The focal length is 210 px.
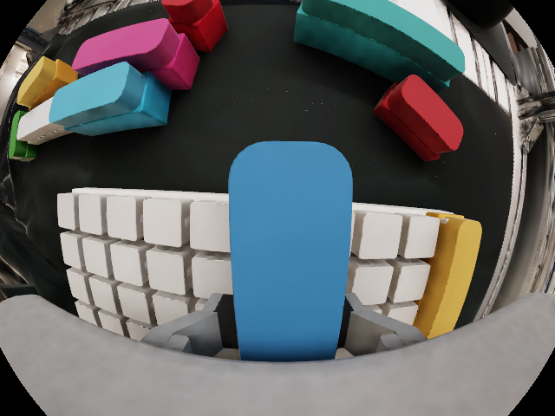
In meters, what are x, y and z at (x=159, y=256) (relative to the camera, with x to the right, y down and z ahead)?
(-0.071, 0.030, 0.113)

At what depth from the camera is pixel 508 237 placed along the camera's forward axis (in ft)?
0.527

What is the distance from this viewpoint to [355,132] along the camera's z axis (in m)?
0.148

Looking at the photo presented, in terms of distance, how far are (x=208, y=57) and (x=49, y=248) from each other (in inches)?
10.61

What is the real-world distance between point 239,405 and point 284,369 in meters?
0.012

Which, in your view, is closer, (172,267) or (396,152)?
(172,267)

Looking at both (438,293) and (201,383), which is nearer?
(201,383)

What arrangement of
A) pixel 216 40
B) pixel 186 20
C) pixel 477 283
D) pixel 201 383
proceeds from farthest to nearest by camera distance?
pixel 477 283, pixel 216 40, pixel 186 20, pixel 201 383

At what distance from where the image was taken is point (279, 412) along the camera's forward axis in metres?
0.022

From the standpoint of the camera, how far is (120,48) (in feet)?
0.274

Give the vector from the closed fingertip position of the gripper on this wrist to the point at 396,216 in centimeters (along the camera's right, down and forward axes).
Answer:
(6.7, -3.9, 2.5)

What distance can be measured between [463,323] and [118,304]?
1.212 feet

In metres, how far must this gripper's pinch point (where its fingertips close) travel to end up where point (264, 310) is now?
0.040

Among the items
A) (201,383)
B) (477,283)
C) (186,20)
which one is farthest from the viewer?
(477,283)

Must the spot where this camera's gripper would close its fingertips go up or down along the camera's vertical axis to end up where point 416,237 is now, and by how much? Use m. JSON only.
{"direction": "up", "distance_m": 0.025}

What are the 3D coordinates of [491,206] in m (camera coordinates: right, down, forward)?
(0.242, -0.001, 0.155)

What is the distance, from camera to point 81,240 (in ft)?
0.375

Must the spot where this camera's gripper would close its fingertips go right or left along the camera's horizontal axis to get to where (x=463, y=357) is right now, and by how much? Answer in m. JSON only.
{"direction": "right", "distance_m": 0.036}

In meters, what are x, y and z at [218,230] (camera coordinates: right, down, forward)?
(-0.032, 0.012, 0.111)

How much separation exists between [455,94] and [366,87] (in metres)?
0.113

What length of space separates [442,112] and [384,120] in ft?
0.157

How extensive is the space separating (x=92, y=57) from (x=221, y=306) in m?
0.181

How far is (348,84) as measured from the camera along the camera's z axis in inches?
5.68

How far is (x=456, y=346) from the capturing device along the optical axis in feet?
0.092

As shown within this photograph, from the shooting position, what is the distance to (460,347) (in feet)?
0.089

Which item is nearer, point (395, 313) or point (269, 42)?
point (395, 313)

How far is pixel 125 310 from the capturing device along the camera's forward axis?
0.386 feet
